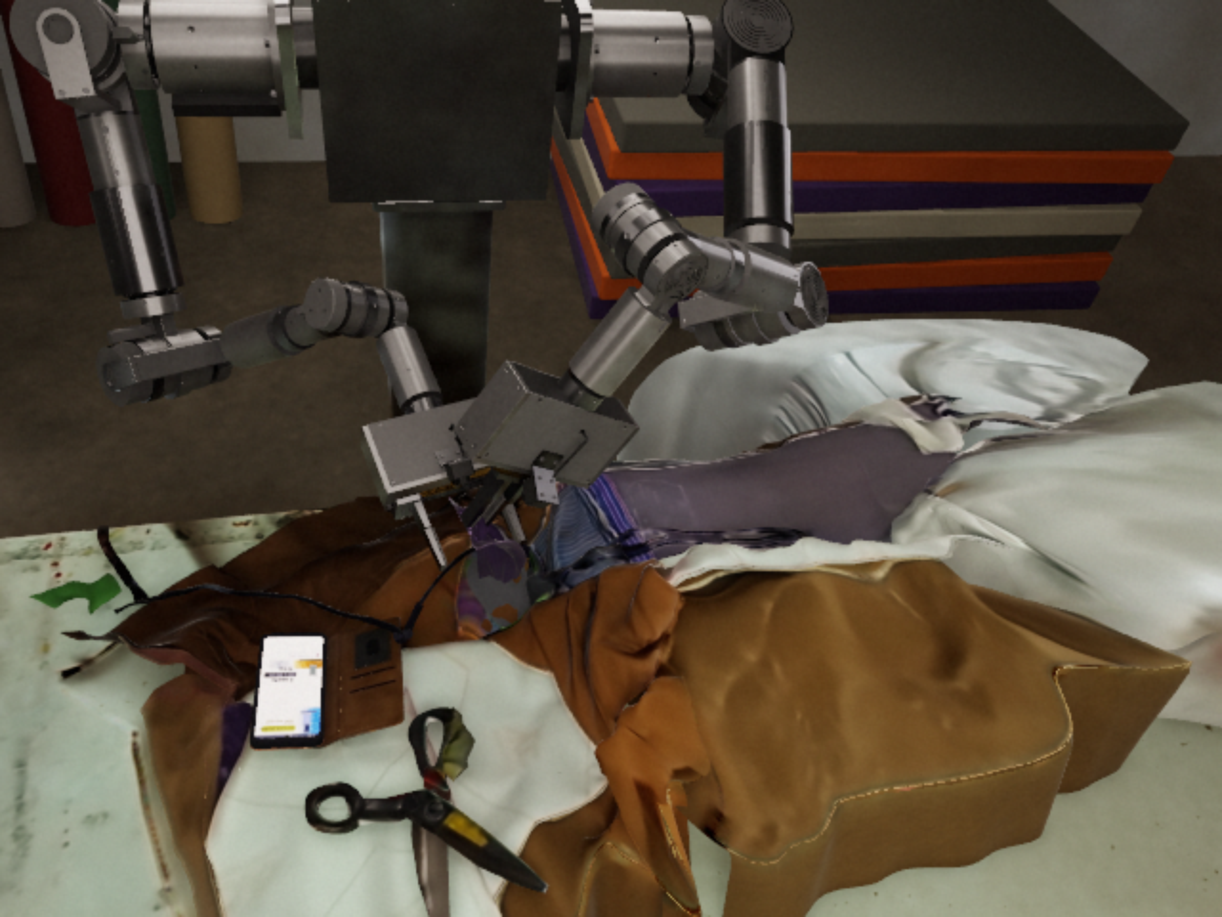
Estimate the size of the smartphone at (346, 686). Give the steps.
Actual size ≈ 16.8 cm
Opposite edges: (254, 690), (402, 684)
Apparent size = √((402 − 254)² + (690 − 684)²) = 148 px
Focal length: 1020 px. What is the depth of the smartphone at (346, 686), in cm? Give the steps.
Depth = focal length × actual size ÷ apparent size = 1020 × 16.8 ÷ 148 = 115.8 cm
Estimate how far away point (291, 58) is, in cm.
111.9
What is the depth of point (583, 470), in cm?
96.7
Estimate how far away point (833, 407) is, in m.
1.592
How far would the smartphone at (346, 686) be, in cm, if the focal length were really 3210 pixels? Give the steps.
Depth = focal length × actual size ÷ apparent size = 3210 × 16.8 ÷ 148 = 364.4 cm
